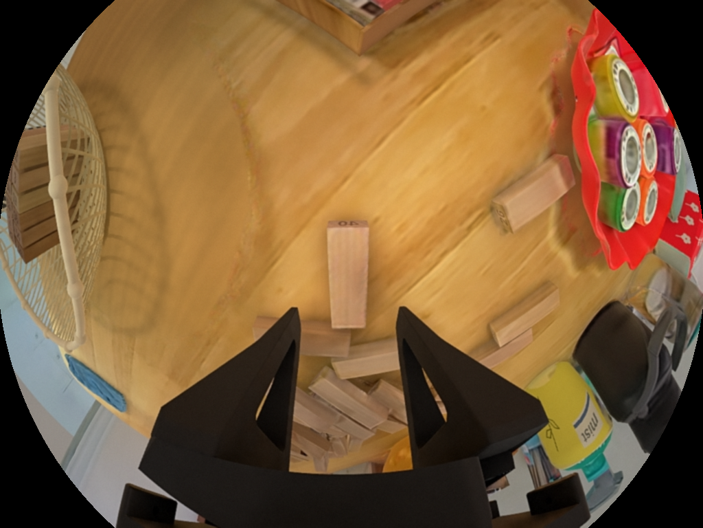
> Which is farther away in this picture, the dark jug at (610, 343) or the cream basket at (91, 218)?
1. the dark jug
2. the cream basket
1. the dark jug
> how far away is the tan block at (345, 248) from the camera in this shot
1. 27.7 cm
2. 2.6 cm
3. 12.6 cm
4. 5.8 cm
3. 12.6 cm
> At what distance from the camera does the yellow spray bottle at (564, 430) appear?
1. 14.4 cm
2. 57.1 cm
3. 28.7 cm
4. 7.2 cm
1. 14.4 cm
